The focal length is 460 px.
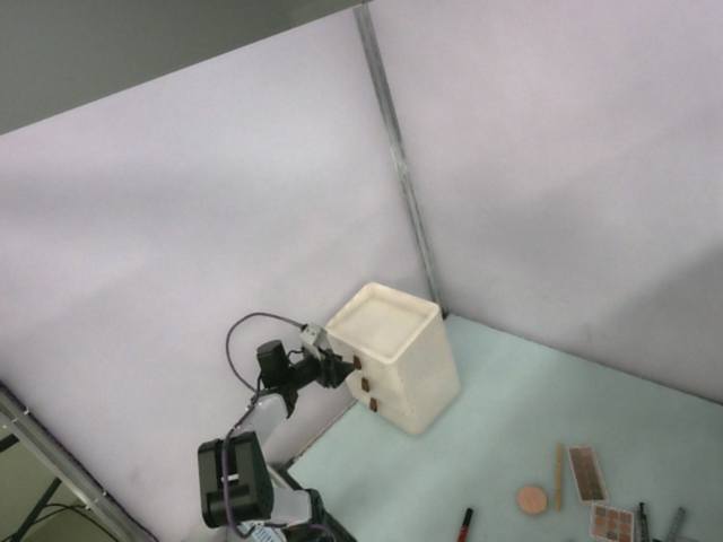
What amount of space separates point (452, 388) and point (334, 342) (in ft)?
1.09

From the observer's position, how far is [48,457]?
0.84 m

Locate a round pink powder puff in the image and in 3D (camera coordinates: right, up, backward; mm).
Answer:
[531,497], at (345, -460, -930)

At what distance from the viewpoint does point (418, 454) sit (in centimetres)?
110.7

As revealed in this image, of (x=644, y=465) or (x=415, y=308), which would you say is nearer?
(x=644, y=465)

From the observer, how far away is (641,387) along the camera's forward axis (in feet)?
3.54

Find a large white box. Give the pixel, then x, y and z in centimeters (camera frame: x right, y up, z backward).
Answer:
(402, 393), at (9.7, -28.9, -108.1)

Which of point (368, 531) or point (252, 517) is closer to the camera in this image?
point (252, 517)

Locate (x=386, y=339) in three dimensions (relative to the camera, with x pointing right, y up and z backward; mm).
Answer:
(62, -167, -1116)

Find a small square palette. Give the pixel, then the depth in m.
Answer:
[620,524], 0.840 m

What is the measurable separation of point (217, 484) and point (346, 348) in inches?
20.53

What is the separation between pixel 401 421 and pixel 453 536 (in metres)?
0.29

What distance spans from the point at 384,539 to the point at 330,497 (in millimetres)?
174

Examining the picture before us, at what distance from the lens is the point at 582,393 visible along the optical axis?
3.656 feet

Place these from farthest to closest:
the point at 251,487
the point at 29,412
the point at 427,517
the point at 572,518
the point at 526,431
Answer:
1. the point at 526,431
2. the point at 427,517
3. the point at 572,518
4. the point at 29,412
5. the point at 251,487

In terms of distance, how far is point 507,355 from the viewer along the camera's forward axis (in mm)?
1293

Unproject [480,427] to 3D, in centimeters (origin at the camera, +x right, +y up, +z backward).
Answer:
(29.1, -38.2, -111.9)

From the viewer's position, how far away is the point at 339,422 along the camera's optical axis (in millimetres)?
1267

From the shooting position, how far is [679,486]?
2.876ft

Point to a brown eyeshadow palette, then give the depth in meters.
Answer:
[593,489], 0.906 meters

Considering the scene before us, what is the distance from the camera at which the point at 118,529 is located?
0.96m
